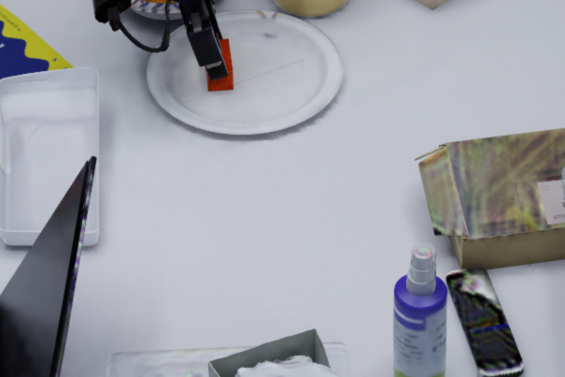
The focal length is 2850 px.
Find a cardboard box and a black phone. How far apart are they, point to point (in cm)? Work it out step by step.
Cardboard box: pixel (503, 182), depth ≈ 298.2 cm
Black phone: pixel (485, 341), depth ≈ 288.5 cm
Offset across the image ≈ 16.1 cm
Depth offset = 298.2 - 288.5 = 9.7 cm
Total distance = √(offset across the image² + depth offset²) = √(16.1² + 9.7²) = 18.8 cm
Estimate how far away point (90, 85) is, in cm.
315.4
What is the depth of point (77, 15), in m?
3.336
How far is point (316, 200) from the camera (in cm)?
307.2
